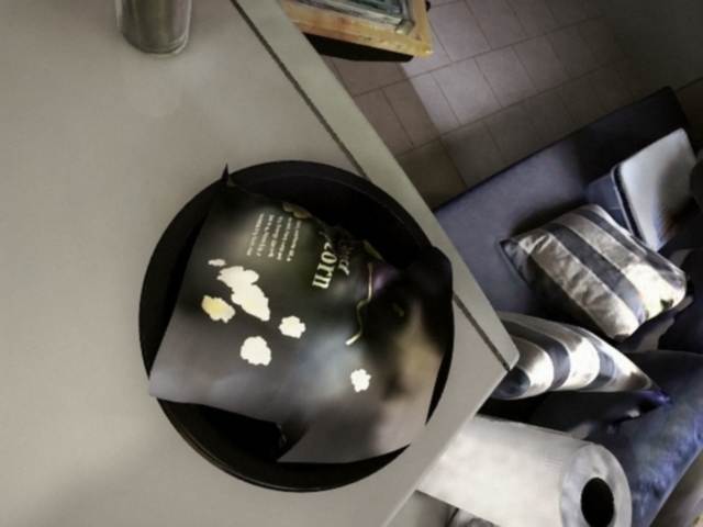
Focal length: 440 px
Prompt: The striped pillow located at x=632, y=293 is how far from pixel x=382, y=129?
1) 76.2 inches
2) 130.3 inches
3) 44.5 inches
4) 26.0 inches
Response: 3

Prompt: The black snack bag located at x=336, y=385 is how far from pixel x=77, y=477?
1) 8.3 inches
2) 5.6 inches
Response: 2

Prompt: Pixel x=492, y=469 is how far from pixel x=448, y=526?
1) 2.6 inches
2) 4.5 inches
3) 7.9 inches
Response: 3

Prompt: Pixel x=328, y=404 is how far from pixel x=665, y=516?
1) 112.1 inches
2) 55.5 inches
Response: 2

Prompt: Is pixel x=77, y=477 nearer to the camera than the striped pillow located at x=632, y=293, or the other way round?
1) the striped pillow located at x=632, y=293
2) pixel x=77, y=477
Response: 2

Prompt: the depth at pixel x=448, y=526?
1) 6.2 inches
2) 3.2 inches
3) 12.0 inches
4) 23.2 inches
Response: 4

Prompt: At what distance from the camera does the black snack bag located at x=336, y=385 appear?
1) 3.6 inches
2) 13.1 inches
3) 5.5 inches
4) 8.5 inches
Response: 4

